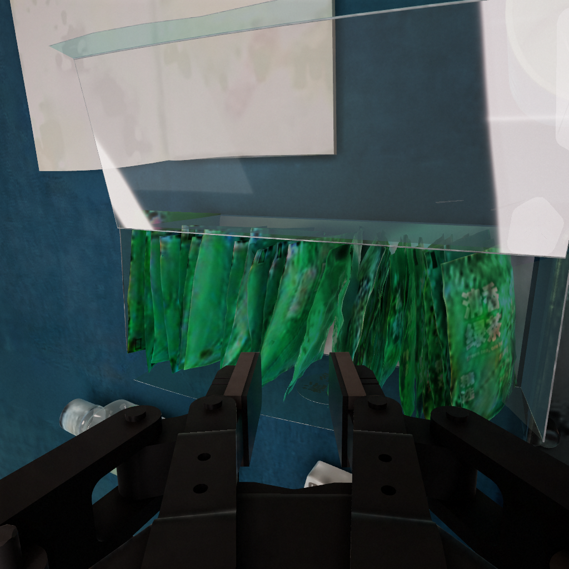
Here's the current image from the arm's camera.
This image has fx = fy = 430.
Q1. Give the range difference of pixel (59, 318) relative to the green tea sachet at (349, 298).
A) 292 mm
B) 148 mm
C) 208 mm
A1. C)

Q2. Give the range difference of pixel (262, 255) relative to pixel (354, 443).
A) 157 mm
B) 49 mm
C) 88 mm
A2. A)

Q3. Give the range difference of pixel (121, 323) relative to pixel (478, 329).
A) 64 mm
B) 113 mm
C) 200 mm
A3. C)

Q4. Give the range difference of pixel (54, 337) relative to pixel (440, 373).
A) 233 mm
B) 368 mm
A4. A)

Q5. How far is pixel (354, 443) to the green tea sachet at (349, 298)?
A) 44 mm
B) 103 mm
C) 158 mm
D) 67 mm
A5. C)

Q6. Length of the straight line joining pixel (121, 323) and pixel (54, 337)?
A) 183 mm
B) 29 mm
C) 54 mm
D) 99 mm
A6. D)

